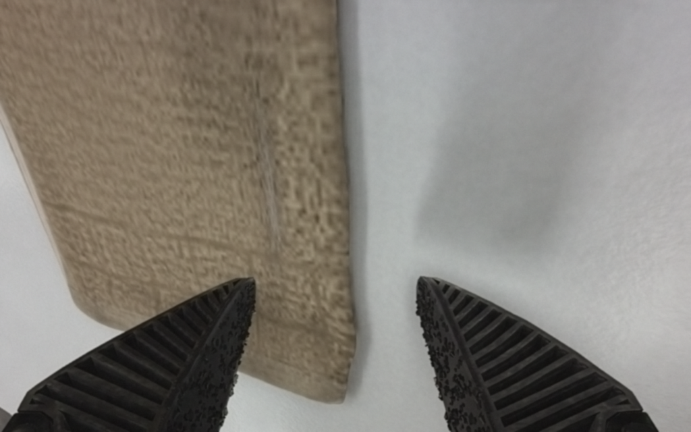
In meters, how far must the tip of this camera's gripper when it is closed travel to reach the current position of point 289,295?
0.043

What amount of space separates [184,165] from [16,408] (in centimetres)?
40.6

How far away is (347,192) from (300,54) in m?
0.039

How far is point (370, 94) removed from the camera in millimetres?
118

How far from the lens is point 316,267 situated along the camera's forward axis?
0.490 feet

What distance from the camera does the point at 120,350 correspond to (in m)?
0.089

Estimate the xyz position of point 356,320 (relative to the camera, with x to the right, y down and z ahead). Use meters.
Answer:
(0.004, 0.037, 0.160)

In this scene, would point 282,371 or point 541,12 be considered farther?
point 282,371

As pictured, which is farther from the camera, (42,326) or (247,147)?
(42,326)

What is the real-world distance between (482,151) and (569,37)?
0.100 feet

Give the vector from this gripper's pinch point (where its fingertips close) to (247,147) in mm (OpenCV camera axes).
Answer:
(-28, -40, 15)

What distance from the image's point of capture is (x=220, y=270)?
0.174 metres

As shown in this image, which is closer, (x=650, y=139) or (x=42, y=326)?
(x=650, y=139)

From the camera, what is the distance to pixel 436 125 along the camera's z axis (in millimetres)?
114

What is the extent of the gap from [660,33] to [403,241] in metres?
0.077

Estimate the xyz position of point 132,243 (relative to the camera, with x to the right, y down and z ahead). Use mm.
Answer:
(-90, 12, 192)

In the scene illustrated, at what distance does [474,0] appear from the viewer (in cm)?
9.8

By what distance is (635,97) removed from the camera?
0.093 meters

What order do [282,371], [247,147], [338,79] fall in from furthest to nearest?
[282,371]
[247,147]
[338,79]

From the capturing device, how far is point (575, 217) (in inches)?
4.31

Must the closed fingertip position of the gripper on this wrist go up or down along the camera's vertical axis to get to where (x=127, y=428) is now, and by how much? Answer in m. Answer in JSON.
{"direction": "down", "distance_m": 0.017}

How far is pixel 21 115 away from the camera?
0.596 feet

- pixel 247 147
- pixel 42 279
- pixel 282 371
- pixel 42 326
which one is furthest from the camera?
pixel 42 326

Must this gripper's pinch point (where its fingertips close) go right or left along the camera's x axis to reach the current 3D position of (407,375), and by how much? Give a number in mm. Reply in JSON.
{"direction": "right", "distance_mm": 24}

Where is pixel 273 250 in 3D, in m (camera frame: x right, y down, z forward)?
(-0.025, 0.012, 0.155)

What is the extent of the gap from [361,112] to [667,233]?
78mm

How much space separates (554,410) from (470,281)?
0.058 meters
